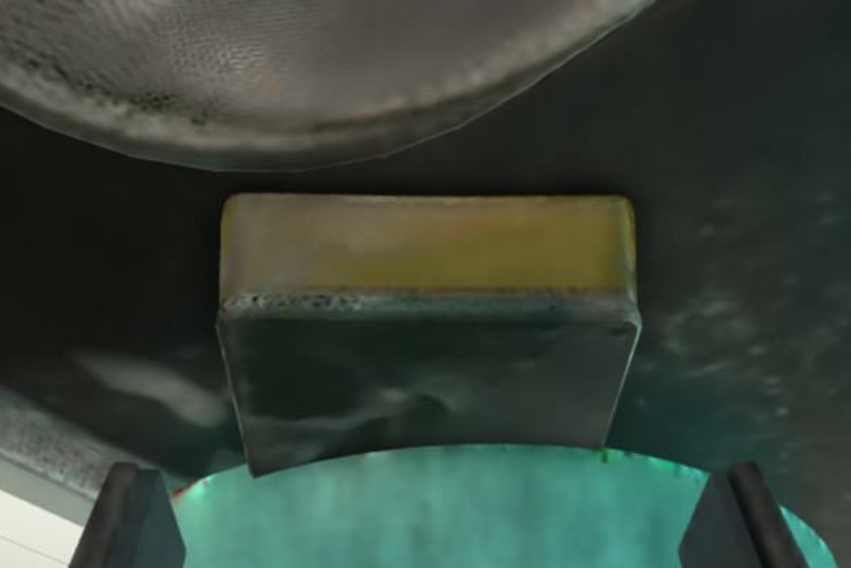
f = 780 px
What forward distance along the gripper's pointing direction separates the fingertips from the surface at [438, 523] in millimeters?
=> 19
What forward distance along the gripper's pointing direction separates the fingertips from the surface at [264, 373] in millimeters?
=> 31
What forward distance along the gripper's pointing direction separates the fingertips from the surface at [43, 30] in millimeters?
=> 58
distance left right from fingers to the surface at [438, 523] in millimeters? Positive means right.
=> 3
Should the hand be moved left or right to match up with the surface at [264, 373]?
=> left
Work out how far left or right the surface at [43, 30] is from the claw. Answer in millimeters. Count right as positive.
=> -63
